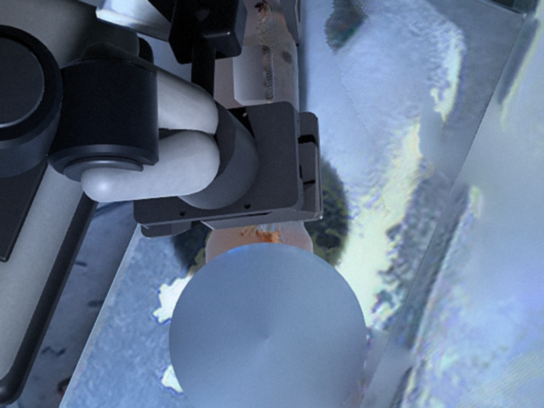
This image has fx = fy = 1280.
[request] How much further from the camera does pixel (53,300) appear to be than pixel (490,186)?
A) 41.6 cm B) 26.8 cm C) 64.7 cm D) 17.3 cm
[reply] C
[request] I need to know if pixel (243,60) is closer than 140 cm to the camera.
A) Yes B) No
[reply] A
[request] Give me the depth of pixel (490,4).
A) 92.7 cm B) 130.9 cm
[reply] A
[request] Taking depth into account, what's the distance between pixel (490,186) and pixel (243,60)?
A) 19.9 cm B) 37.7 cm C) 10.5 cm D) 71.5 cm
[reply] A
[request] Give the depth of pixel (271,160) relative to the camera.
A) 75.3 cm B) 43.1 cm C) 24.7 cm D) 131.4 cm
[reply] A
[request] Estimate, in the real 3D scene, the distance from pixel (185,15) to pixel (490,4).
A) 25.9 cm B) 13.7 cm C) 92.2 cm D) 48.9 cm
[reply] A
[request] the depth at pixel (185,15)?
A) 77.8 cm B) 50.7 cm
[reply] A
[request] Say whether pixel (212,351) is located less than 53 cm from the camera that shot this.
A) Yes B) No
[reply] B
